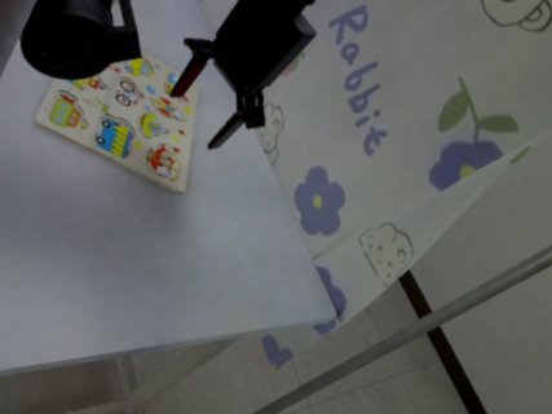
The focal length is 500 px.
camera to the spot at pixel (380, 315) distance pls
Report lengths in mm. 2301 millimetres.
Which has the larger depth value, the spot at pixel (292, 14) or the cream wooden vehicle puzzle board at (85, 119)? The cream wooden vehicle puzzle board at (85, 119).
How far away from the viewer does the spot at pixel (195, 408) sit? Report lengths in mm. 1429 millimetres.
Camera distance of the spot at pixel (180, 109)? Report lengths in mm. 894 millimetres.
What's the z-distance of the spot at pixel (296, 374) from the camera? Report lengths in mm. 1751 millimetres.
